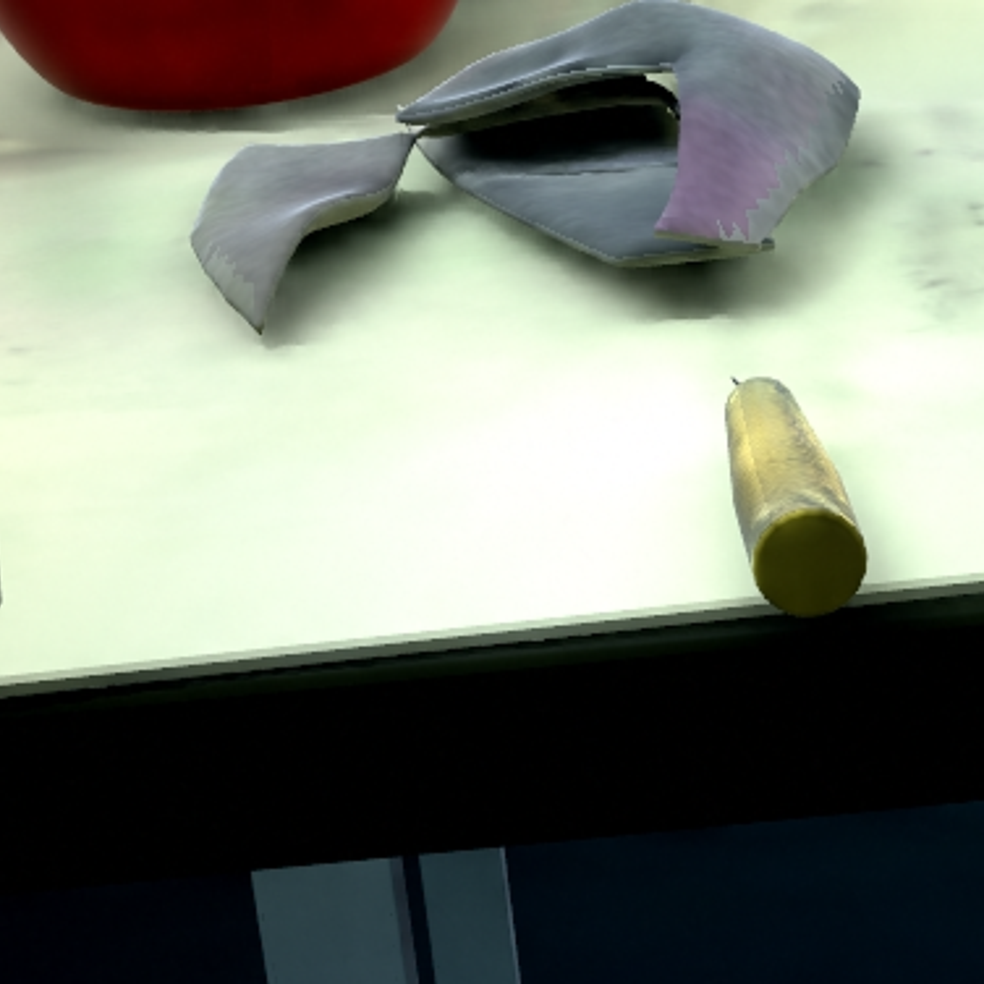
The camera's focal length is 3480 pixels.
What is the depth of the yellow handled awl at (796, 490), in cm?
54.8
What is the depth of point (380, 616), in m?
0.553
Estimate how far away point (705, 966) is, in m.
2.166
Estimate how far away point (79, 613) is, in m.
0.564
